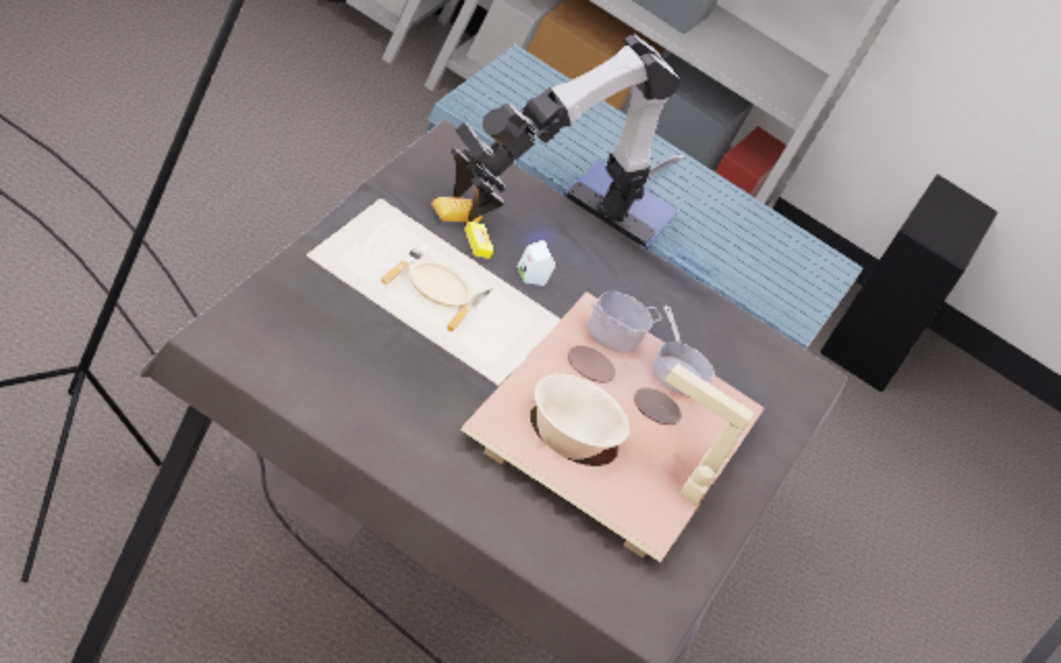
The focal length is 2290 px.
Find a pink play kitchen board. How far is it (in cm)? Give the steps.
Location: (657, 467)
Edges: (521, 362), (710, 487)
Size in the image = √((710 - 521)² + (487 - 362)²) = 227 px
Real size ≈ 42.2 cm
Distance from the camera = focal length · real size / size in the image = 2290 · 42.2 / 227 = 425.7 cm
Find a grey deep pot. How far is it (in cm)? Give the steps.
Location: (618, 332)
Edges: (590, 305), (644, 337)
Size in the image = √((644 - 590)² + (337 - 305)²) = 63 px
Real size ≈ 12.1 cm
Distance from the camera = focal length · real size / size in the image = 2290 · 12.1 / 63 = 439.8 cm
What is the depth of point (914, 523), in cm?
600.5
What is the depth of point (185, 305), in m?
5.377
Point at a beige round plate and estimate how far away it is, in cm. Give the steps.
Location: (427, 272)
Edges: (411, 265), (467, 302)
Size in the image = √((467 - 411)² + (302 - 265)²) = 67 px
Real size ≈ 12.7 cm
Distance from the camera = focal length · real size / size in the image = 2290 · 12.7 / 67 = 434.1 cm
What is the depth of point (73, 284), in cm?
525.6
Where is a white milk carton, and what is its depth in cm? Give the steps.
Location: (539, 270)
Edges: (526, 246), (545, 283)
Size in the image = √((545 - 526)² + (283 - 246)²) = 42 px
Real size ≈ 8.2 cm
Distance from the camera = focal length · real size / size in the image = 2290 · 8.2 / 42 = 447.1 cm
